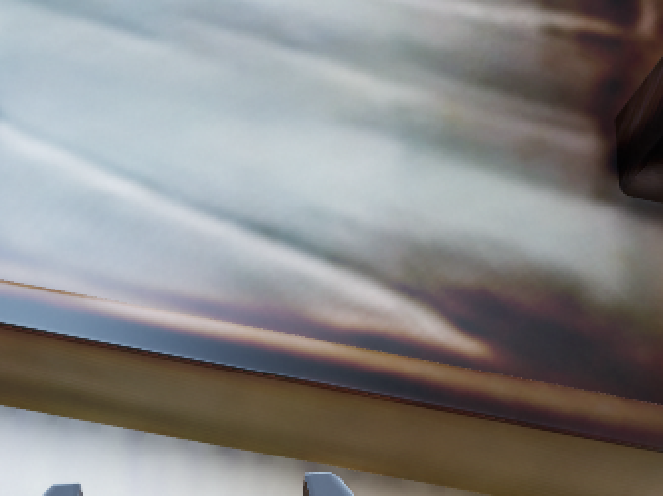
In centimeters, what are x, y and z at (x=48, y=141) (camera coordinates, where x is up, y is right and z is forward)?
(1.9, -4.9, 19.0)

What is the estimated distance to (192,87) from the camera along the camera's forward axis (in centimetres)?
20.3

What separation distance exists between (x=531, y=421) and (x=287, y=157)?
6.7 cm

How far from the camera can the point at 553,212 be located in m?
0.21

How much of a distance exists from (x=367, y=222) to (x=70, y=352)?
6.6cm

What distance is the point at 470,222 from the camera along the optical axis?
0.20 metres

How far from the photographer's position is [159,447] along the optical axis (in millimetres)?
178

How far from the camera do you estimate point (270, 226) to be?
193mm

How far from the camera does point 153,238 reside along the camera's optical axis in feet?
0.61

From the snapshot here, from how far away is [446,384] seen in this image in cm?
16.0

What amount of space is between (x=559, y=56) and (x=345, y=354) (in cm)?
10.0

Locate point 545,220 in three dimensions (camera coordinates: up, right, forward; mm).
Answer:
(5, 39, 209)

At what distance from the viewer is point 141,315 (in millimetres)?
152

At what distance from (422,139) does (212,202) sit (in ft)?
0.14

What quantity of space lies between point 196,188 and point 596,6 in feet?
0.33

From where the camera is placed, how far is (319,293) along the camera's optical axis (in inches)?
7.46

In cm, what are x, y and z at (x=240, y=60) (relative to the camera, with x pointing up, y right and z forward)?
(3.6, -1.7, 20.9)
